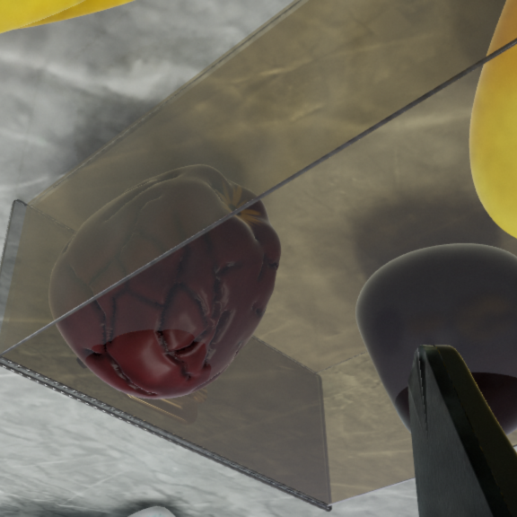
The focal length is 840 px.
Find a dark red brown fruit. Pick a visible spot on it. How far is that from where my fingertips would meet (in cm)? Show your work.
Where the fingertips would meet: at (165, 417), depth: about 14.5 cm
Dark red brown fruit: at (175, 354), depth: about 23.6 cm
Ahead = object depth - fingertip depth = 23.6 - 14.5 = 9.1 cm
Right of the fingertips: about -0.1 cm
Down from the fingertips: about -0.1 cm
Total distance = sqrt(ahead^2 + right^2 + down^2) = sqrt(9.1^2 + (-0.1)^2 + (-0.1)^2) = 9.1 cm
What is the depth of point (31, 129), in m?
0.256
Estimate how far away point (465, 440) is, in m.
0.119
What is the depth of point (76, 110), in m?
0.250
